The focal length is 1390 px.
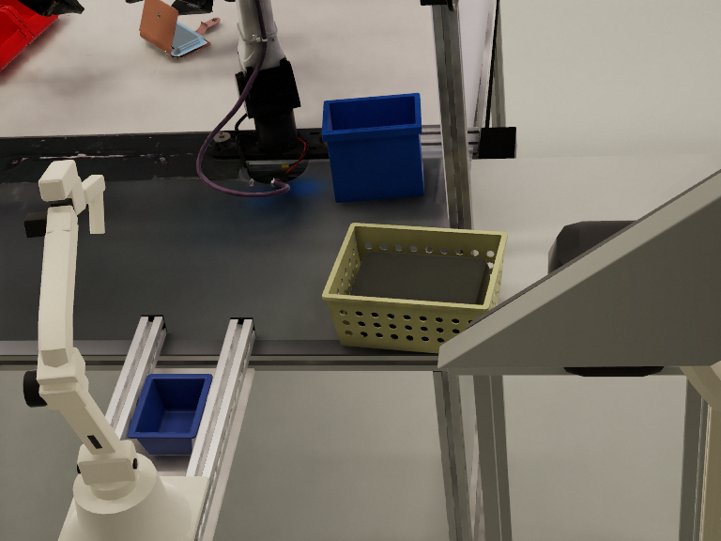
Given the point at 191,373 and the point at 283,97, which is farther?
the point at 283,97

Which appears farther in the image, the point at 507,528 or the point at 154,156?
the point at 507,528

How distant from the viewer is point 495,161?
2.07 metres

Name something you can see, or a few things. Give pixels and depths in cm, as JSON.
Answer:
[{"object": "small blue bin", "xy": [176, 402], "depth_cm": 173.8}, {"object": "pale yellow basket", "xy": [382, 307], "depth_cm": 170.9}, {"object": "card holder", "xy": [152, 22], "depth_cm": 242.3}]

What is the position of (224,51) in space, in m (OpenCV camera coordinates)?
(-0.236, -0.381, 2.418)

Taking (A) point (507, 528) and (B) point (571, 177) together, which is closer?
(B) point (571, 177)

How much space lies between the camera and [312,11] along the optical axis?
8.191ft

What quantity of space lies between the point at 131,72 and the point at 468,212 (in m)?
0.81

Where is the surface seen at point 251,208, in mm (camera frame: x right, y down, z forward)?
(-160, -91, 2037)

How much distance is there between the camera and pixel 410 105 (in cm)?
200.9

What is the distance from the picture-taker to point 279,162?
213.1cm

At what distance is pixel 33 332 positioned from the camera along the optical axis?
186.2 centimetres

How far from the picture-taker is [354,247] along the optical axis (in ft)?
6.01

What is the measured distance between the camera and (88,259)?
197.9 centimetres

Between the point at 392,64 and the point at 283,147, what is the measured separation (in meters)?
0.30

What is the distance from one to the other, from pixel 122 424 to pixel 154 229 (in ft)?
1.42

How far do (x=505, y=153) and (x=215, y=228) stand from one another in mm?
452

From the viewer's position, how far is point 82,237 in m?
2.02
